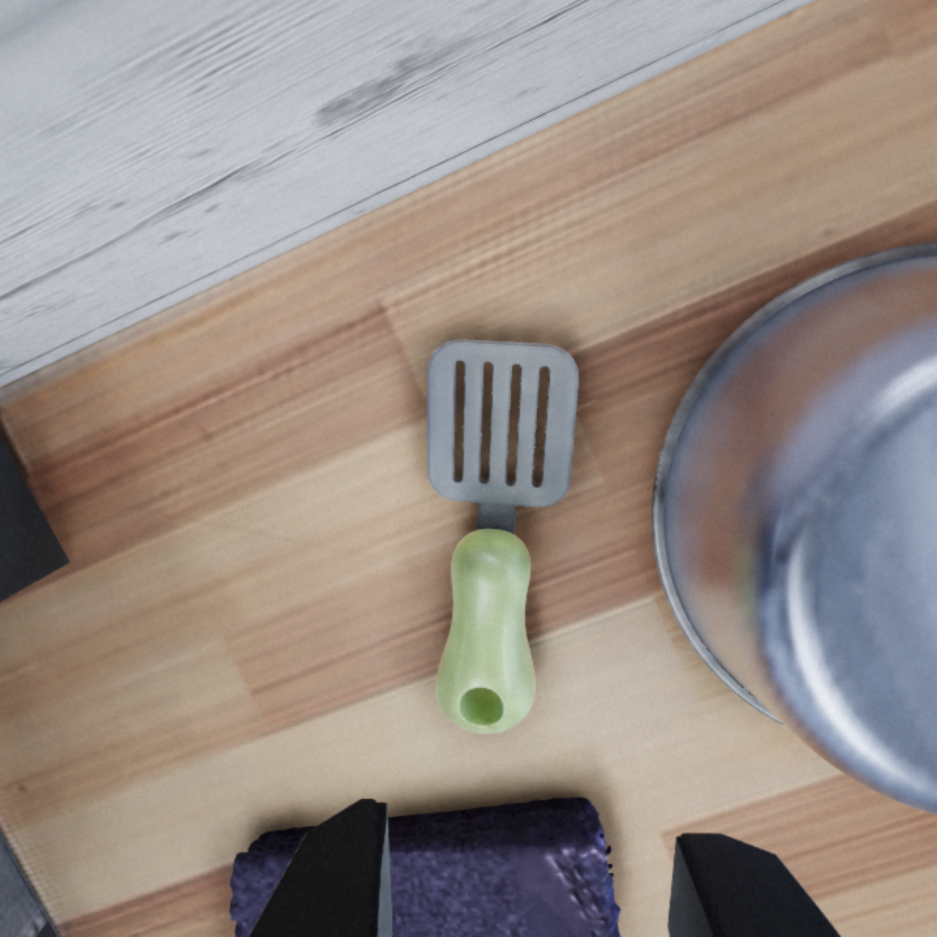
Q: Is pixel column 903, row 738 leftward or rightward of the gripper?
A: Right.
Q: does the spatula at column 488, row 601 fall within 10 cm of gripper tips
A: yes
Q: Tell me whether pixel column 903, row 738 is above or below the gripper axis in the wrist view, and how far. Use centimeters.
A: Move 0.7 cm up.
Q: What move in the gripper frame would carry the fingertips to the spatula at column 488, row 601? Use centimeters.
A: Move 0.6 cm left, 1.3 cm up and 5.9 cm forward.
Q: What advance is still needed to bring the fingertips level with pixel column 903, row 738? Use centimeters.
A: About 2.1 cm along the axis.
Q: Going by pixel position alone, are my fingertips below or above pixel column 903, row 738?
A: The fingertips appear below pixel column 903, row 738 in the photo.
